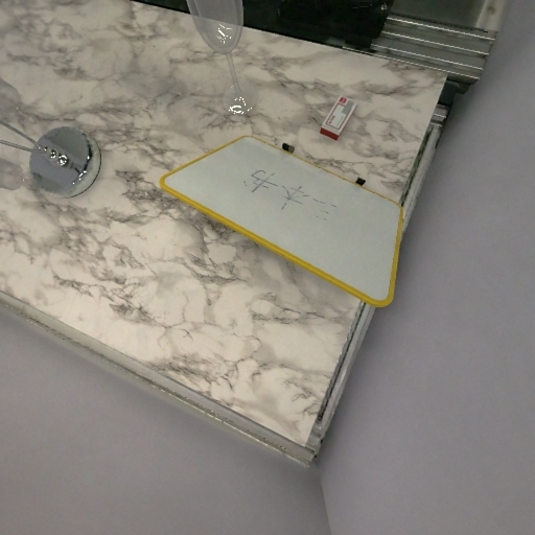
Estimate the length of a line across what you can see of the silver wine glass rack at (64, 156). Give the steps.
Physical span ≈ 13.4 cm
Edge pixels: (46, 192), (51, 129)
Span in the image = √((51 − 46)² + (192 − 129)²) = 63 px
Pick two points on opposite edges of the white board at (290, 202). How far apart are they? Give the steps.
Physical span ≈ 29.8 cm
Edge pixels: (204, 154), (396, 261)
Span in the image = √((396 − 204)² + (261 − 154)²) = 220 px
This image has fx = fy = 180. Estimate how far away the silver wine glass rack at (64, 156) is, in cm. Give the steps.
Distance = focal length × physical span / span in the image = 180 × 13.4 / 63 = 38.3 cm
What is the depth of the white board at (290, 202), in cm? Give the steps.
Distance = focal length × physical span / span in the image = 180 × 29.8 / 220 = 24.4 cm
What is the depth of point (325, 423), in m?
0.326
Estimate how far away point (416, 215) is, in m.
0.351
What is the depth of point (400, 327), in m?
0.274
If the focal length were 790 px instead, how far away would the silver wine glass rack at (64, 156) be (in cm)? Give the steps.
Distance = focal length × physical span / span in the image = 790 × 13.4 / 63 = 168.0 cm
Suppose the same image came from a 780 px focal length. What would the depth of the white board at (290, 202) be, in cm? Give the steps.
Distance = focal length × physical span / span in the image = 780 × 29.8 / 220 = 105.7 cm
